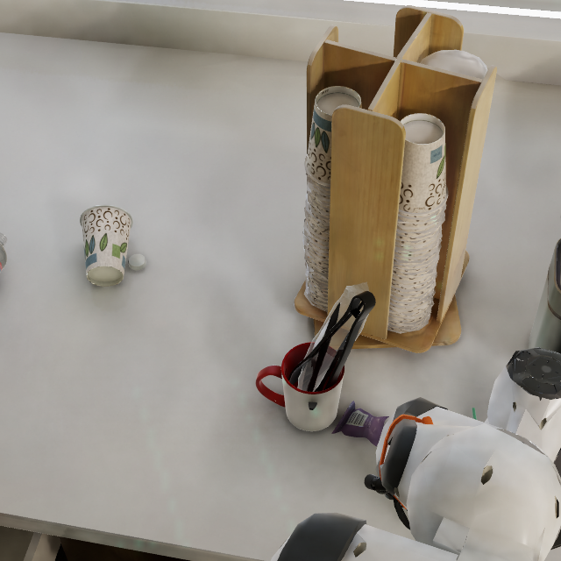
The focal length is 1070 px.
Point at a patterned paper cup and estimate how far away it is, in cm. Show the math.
Pixel: (104, 238)
Opposite edges: (106, 205), (106, 286)
Apparent size = 286 − 205 = 81 px
True size ≈ 13.3 cm
Distance from the camera = focal length × true size ÷ apparent size = 1070 × 13.3 ÷ 81 = 175.7 cm
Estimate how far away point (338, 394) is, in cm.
150.0
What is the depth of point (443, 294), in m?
1.570
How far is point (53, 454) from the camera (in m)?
1.545
